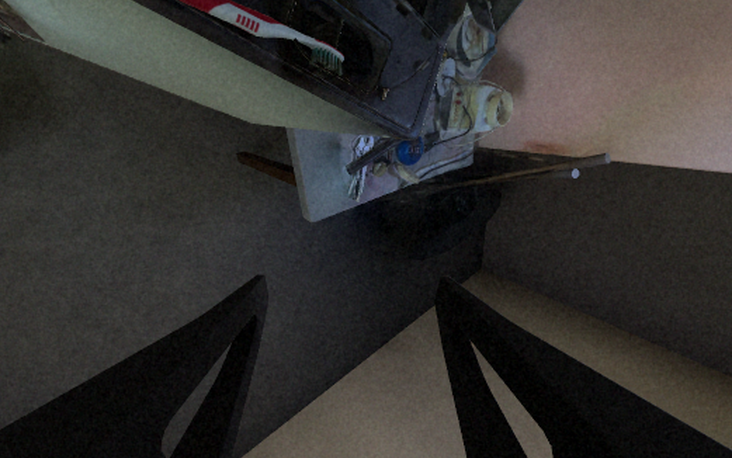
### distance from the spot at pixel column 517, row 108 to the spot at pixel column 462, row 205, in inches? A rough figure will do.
36

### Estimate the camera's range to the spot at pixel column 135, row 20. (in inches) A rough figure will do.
8

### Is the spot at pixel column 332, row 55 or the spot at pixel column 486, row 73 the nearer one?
spot at pixel column 332, row 55

